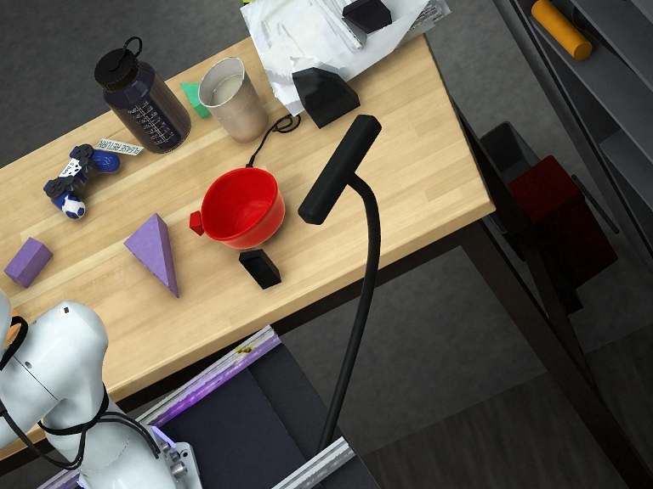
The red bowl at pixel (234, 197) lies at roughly 3.69m from the camera.
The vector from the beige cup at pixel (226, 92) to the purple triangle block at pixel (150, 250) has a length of 0.30m.
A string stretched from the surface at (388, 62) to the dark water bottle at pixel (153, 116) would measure 0.41m.
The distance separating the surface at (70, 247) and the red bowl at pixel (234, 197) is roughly 0.33m.
